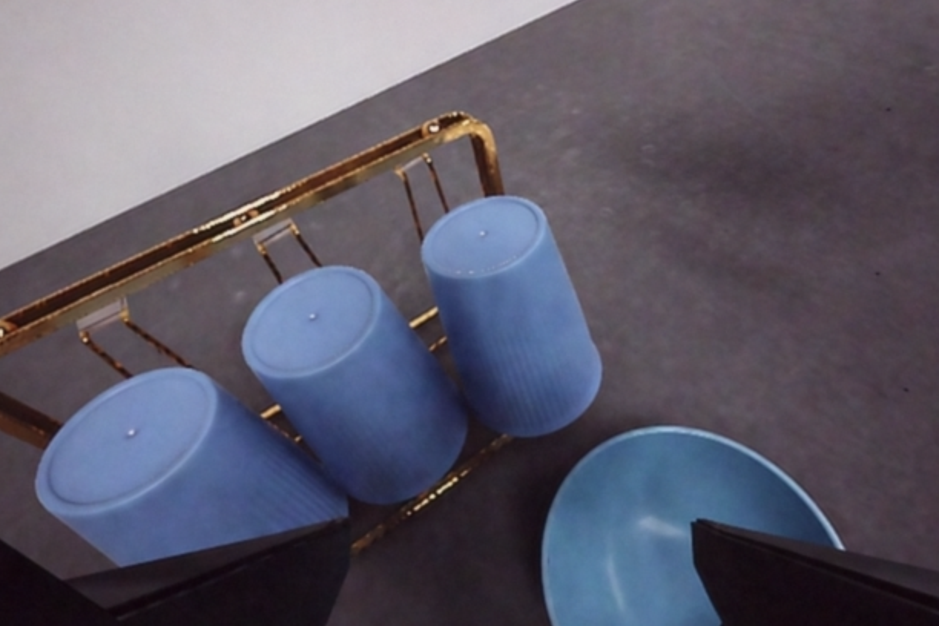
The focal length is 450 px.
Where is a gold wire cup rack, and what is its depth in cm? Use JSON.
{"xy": [401, 155], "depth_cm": 20.0}
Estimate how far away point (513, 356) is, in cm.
20.4
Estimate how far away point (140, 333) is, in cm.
21.2
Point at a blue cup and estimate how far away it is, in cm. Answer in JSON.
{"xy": [339, 350], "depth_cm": 16.8}
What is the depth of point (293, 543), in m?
0.077
